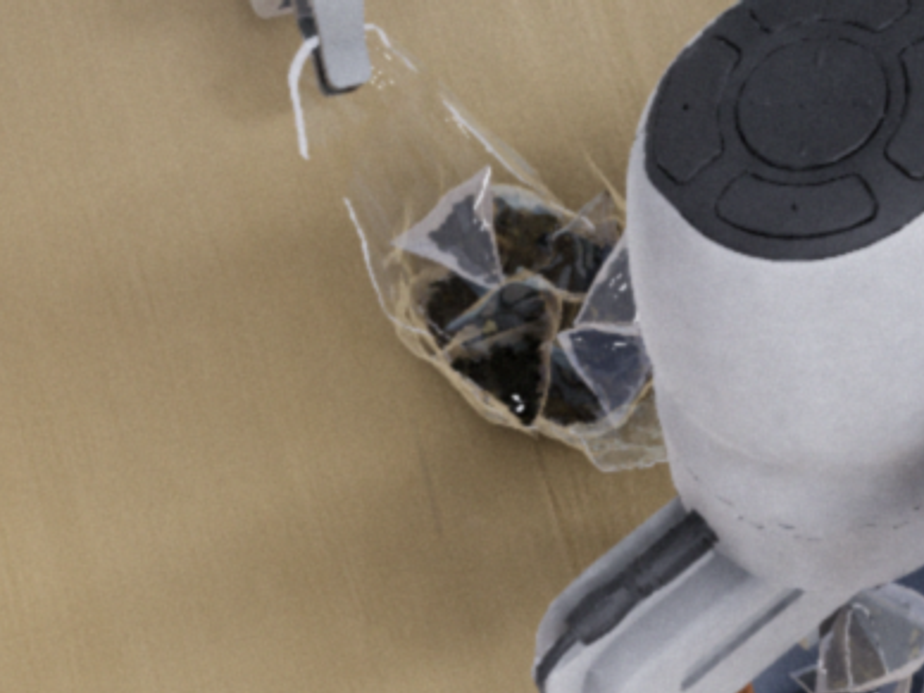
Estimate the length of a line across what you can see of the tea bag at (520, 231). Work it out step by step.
Actual size ≈ 3.0 cm
Opposite edges: (492, 231), (562, 231)
Size in pixels = 562 − 492 = 70 px
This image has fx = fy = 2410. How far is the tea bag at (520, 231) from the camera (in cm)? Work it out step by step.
Distance = focal length × actual size ÷ size in pixels = 2410 × 3.0 ÷ 70 = 103.3 cm
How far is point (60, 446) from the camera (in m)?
1.062
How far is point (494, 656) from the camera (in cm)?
99.3
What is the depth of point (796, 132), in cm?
49.1
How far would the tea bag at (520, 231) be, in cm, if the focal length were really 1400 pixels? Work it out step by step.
Distance = focal length × actual size ÷ size in pixels = 1400 × 3.0 ÷ 70 = 60.0 cm
